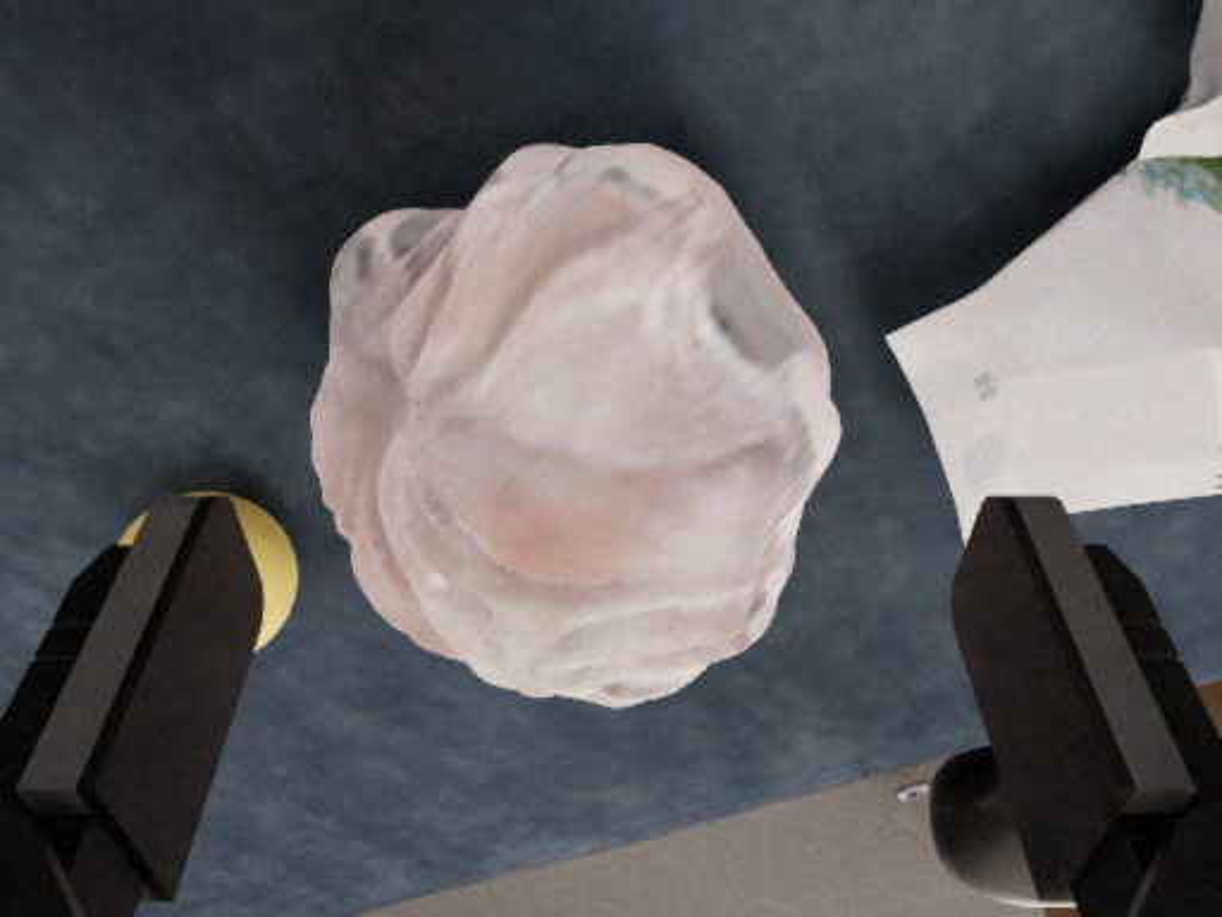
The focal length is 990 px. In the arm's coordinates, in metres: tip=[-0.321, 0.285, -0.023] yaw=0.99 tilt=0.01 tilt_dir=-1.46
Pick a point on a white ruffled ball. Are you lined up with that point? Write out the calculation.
White ruffled ball: at (593, 325)
Where the gripper would land: (611, 222)
Offset right in the picture ≈ -0.004 m
Offset up in the picture ≈ -0.011 m
Picture right, in the arm's axes = (cos(yaw), sin(yaw)) = (cos(0.99), sin(0.99)) = (0.549, 0.836)
Picture up, in the arm's axes = (-sin(yaw), cos(yaw)) = (-0.836, 0.549)
Move = offset right * picture right + offset up * picture up = -0.004 * (0.549, 0.836) + (-0.011) * (-0.836, 0.549) = (0.007, -0.009) m
Target = tip + move = (-0.321, 0.285) + (0.007, -0.009) = (-0.314, 0.276) m
Length of the move = sqrt(0.007^2 + (-0.009)^2) = 0.011 m
Lined up (within 0.02 m)? 0.011 < 0.02, so yes
